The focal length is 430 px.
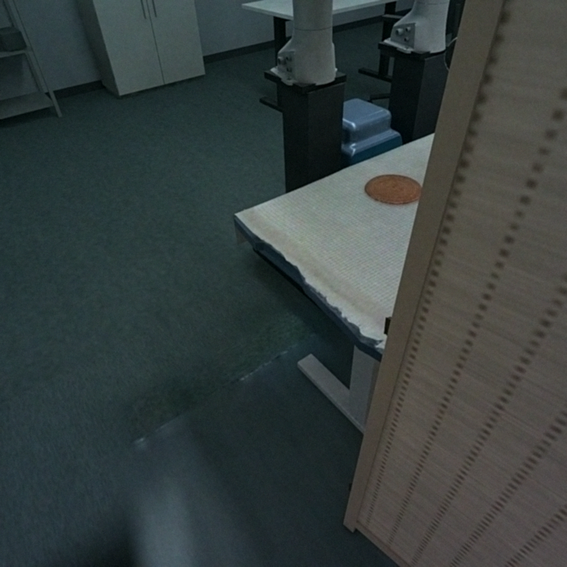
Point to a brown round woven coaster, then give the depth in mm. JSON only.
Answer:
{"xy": [397, 194], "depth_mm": 1188}

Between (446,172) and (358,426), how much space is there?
114.9 cm

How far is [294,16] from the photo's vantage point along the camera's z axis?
1.196 m

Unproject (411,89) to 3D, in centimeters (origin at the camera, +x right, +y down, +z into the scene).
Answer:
(46.4, -70.1, 155.8)

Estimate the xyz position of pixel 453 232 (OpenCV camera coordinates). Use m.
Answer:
(0.202, -0.060, 0.512)

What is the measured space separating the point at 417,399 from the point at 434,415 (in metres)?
0.036

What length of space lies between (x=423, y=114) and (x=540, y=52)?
1.352 m

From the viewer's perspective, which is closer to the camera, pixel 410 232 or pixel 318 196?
pixel 410 232

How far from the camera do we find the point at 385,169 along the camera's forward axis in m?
1.309

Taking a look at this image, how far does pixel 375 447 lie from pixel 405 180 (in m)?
0.744

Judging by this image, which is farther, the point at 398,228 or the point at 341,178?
the point at 341,178

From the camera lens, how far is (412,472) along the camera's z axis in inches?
33.54

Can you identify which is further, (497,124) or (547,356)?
(547,356)

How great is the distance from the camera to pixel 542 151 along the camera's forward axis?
0.403 m

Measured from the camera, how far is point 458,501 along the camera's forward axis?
79.4cm

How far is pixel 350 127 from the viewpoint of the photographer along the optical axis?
151.2cm

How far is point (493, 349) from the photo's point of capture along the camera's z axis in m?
0.560

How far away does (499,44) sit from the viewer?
15.04 inches
